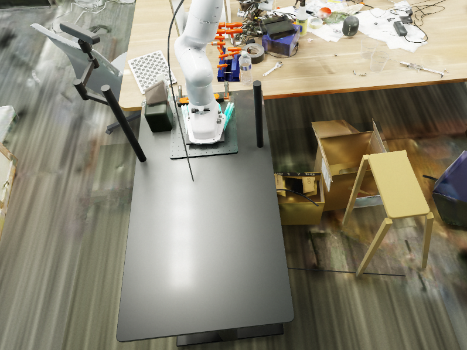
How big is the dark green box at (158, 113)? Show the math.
True span ≈ 22.5 cm
Opposite edges: (155, 83), (160, 131)
Span in pixels = √((160 - 155)² + (131 - 83)²) = 48 px
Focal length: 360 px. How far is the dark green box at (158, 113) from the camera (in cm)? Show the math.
Distance = focal length · true span / span in pixels = 360 · 22.5 / 48 = 168.8 cm
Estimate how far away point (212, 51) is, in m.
2.168
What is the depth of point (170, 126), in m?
1.683
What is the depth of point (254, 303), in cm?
127.2
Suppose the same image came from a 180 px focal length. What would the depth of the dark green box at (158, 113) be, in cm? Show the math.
Distance = focal length · true span / span in pixels = 180 · 22.5 / 48 = 84.4 cm
